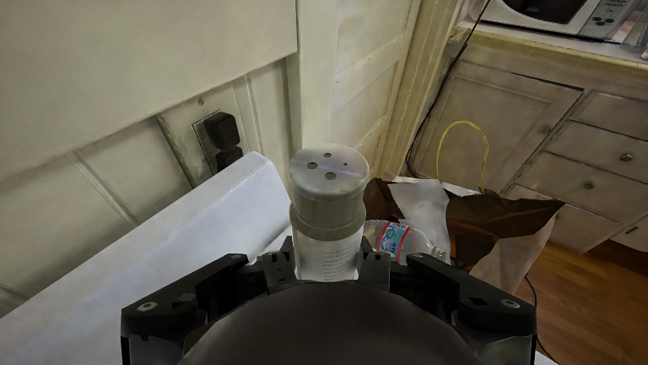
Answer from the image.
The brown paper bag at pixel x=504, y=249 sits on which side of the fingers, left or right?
Right.
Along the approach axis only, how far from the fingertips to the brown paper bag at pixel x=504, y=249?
~8.2 inches.
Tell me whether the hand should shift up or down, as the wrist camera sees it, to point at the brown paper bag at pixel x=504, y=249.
Down.
